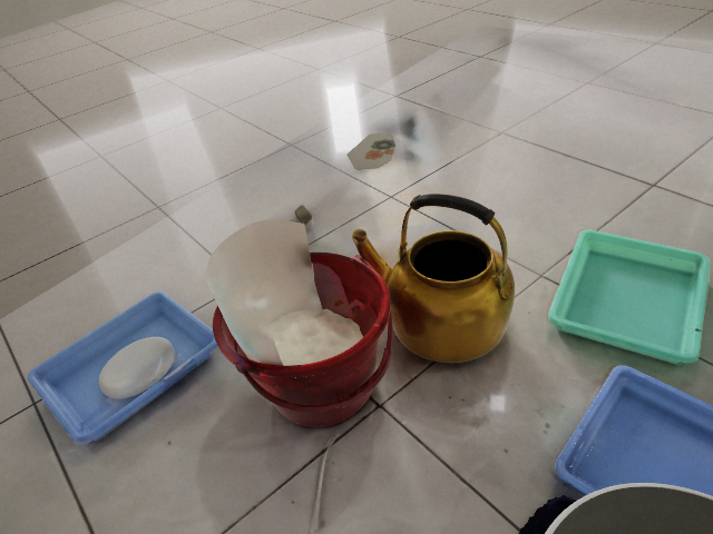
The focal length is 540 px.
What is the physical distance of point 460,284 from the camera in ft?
2.59

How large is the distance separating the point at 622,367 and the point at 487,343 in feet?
0.64

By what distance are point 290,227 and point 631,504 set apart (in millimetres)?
523

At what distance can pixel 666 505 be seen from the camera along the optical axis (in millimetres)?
492

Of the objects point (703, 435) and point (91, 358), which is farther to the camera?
point (91, 358)

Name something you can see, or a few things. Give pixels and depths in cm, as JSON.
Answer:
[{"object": "gold kettle", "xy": [439, 318], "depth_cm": 79.6}, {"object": "red bucket", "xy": [350, 286], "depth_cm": 83.8}, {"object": "blue tray", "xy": [76, 413], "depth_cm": 86.8}, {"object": "green tray", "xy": [654, 307], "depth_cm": 91.3}]

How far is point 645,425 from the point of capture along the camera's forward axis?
2.458ft

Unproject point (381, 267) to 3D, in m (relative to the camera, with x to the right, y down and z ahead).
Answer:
(0.042, 0.001, 0.910)

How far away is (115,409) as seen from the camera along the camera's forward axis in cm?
86.6

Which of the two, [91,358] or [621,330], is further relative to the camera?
[91,358]

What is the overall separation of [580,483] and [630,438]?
0.13 metres

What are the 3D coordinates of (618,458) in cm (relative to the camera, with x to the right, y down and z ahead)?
(35.0, 25.7, 71.6)

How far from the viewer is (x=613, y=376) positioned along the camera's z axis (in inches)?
30.56

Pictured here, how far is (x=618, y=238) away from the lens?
1.01m

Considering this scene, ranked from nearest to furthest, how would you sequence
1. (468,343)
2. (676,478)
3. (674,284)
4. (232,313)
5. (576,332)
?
(232,313) → (676,478) → (468,343) → (576,332) → (674,284)

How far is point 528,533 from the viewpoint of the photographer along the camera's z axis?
2.149 feet

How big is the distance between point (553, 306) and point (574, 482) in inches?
12.10

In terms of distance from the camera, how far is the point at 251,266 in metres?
0.80
